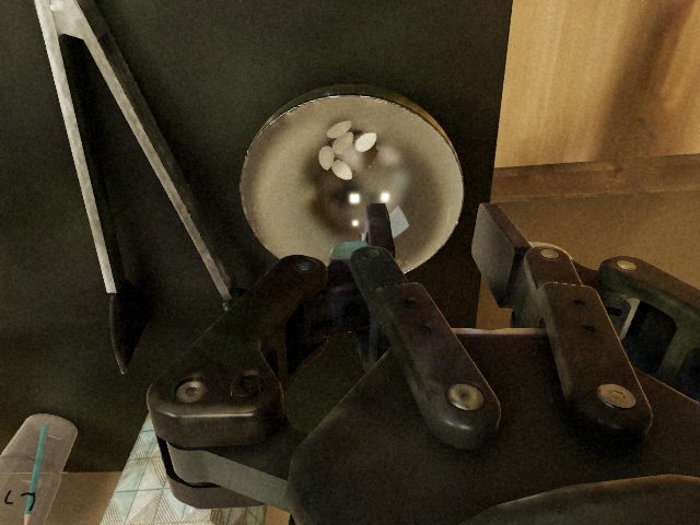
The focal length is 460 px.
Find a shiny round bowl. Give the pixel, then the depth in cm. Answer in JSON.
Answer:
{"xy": [311, 196], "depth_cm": 30.3}

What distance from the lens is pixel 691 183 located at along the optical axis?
97.9 centimetres

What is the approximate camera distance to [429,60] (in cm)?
25.6

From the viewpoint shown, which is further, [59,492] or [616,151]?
[616,151]

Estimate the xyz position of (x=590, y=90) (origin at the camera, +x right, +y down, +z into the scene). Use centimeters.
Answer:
(50.1, -35.9, 95.2)

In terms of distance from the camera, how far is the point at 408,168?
0.951 ft

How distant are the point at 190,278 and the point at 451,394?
1.111ft

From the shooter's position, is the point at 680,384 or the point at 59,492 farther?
the point at 59,492

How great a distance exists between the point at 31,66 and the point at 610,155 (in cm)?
111.7

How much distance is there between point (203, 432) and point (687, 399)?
0.288ft

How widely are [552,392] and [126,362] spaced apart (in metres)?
0.374

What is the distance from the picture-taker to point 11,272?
38.3 centimetres

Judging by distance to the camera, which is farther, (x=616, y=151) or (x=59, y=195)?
(x=616, y=151)

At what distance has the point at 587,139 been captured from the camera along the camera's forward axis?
3.361 feet

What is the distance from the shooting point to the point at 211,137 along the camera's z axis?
0.293 metres

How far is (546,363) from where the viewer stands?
9.2 cm

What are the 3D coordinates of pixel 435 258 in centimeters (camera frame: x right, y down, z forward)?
(6.7, -0.3, 35.4)

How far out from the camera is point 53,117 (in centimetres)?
28.8
